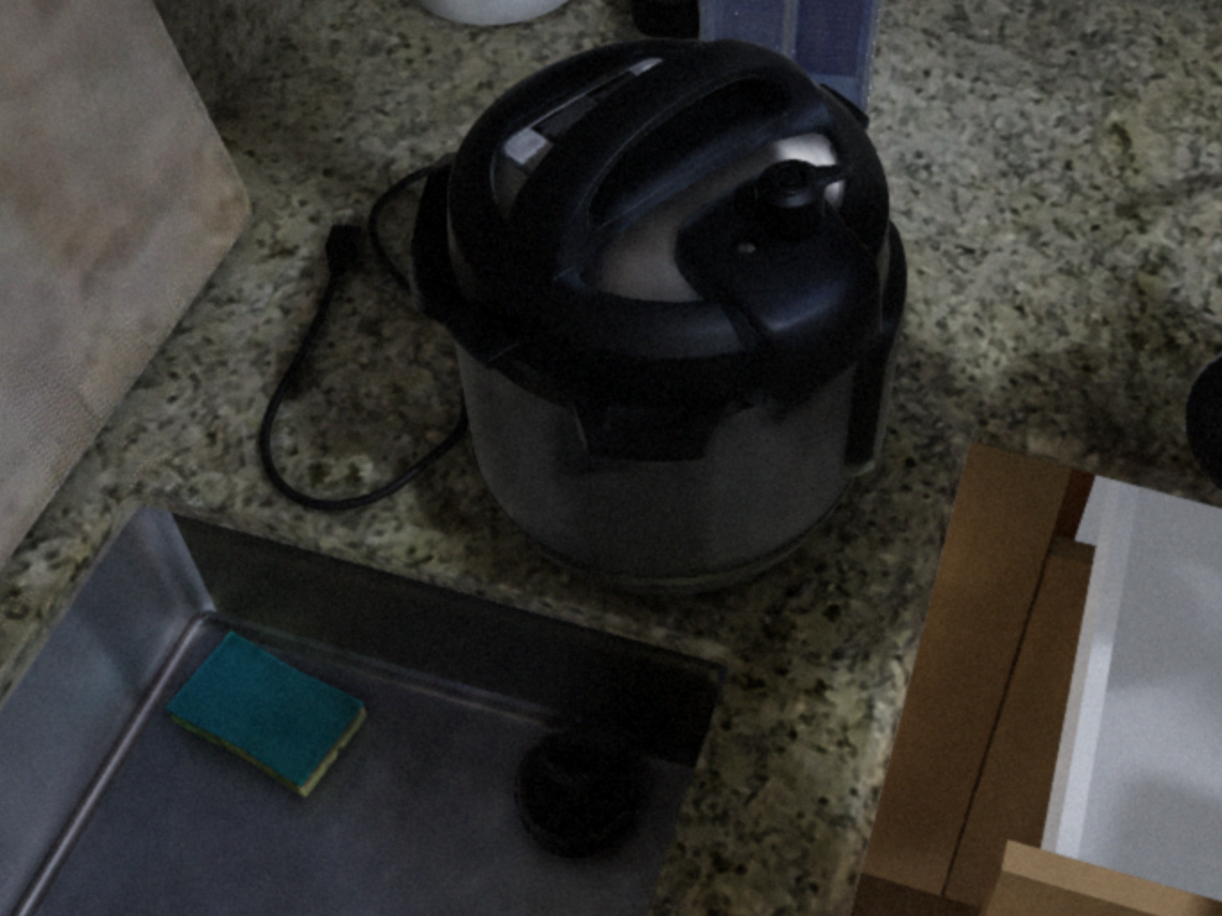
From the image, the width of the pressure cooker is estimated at 22 centimetres.
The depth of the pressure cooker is 73 centimetres.
